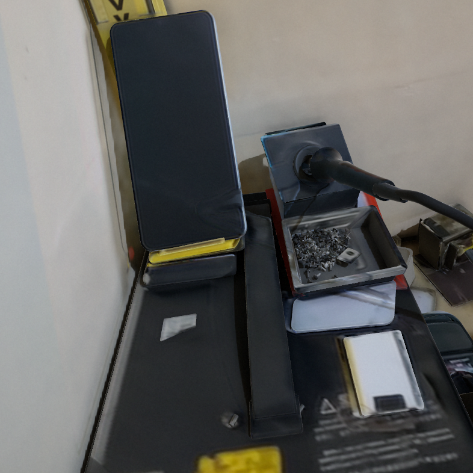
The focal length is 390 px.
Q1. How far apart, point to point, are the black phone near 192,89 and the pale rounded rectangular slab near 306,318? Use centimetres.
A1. about 18.3 cm

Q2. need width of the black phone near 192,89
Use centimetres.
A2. about 8.0 cm

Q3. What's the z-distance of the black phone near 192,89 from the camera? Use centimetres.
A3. about 29.3 cm

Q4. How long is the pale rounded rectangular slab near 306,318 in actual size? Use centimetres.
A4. about 7.0 cm

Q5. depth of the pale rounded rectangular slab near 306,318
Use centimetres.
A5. about 25.8 cm

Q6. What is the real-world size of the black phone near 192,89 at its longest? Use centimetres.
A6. about 17.2 cm

